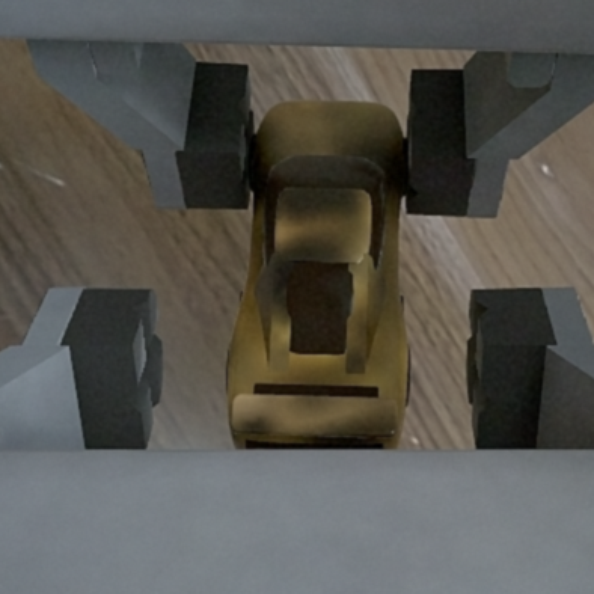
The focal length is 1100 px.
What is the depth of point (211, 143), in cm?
16.2
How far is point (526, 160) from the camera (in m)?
0.374
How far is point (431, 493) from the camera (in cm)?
10.3
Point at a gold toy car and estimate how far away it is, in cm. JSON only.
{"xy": [333, 252], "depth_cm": 15.3}
